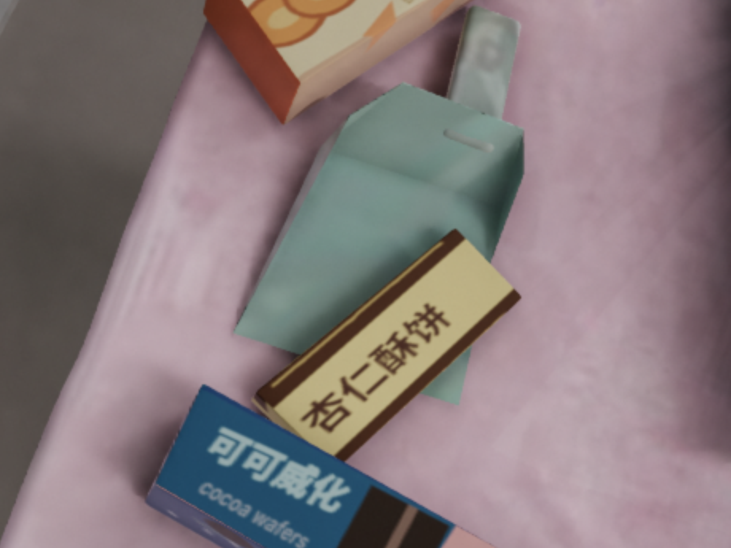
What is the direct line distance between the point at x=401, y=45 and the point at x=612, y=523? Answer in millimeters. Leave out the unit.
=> 268
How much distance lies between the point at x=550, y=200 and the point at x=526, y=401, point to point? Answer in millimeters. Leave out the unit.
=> 111
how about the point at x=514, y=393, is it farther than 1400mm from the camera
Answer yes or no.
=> no
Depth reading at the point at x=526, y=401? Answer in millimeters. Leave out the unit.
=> 590
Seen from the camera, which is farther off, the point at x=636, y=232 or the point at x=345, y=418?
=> point at x=636, y=232
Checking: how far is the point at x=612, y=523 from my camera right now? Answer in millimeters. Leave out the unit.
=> 580
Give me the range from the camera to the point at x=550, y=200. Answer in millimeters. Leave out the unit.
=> 631
